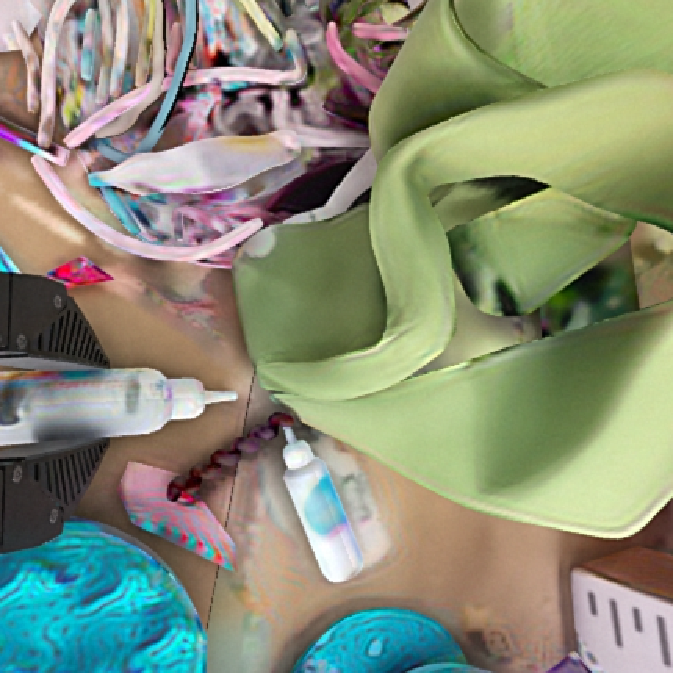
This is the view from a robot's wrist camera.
Q: For this image, determine the depth of the pink angular scrap at (x=187, y=532).
A: 20.9 centimeters
Q: Tell me the distance between the camera and the small white glue bottle at (x=305, y=484).
A: 22.9 centimeters
Q: Does the surface at (x=592, y=434) fall at a range of less than 40 centimeters from the camera?
A: yes
Q: i need the depth for the surface at (x=579, y=111)
A: 13.7 centimeters
Q: Verify: the surface at (x=96, y=633) has smaller depth from the camera than the surface at (x=279, y=82).
A: yes
